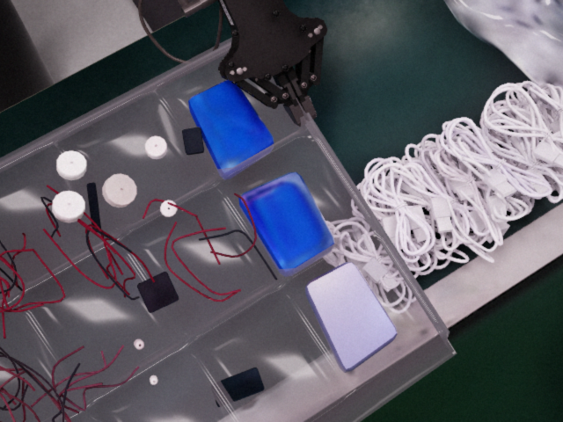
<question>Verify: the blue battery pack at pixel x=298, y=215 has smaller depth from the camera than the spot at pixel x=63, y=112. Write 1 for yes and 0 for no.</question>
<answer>1</answer>
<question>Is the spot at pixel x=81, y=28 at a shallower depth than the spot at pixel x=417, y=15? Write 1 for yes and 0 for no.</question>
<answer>0</answer>
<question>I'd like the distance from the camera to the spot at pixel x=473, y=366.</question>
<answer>About 73.6 centimetres</answer>
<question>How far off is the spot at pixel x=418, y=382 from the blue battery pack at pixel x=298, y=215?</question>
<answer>About 18.6 centimetres</answer>
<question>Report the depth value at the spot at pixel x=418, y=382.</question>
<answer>About 73.1 centimetres</answer>
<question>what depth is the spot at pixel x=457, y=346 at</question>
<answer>About 74.1 centimetres</answer>
